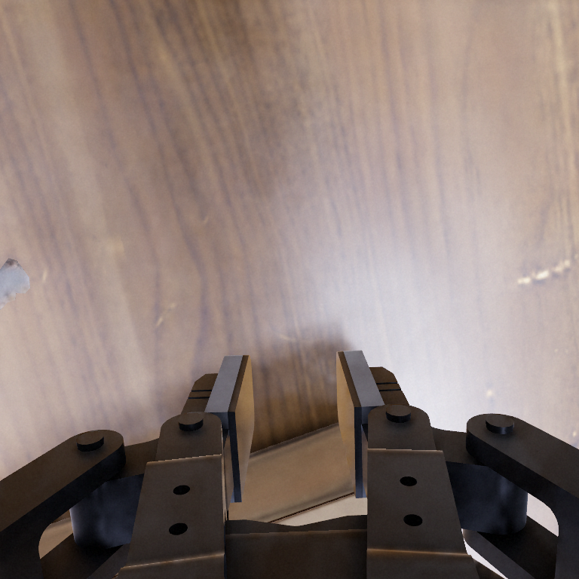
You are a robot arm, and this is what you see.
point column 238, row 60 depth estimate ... 9.1 inches
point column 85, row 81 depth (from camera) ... 9.2 inches
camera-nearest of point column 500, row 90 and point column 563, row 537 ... point column 563, row 537
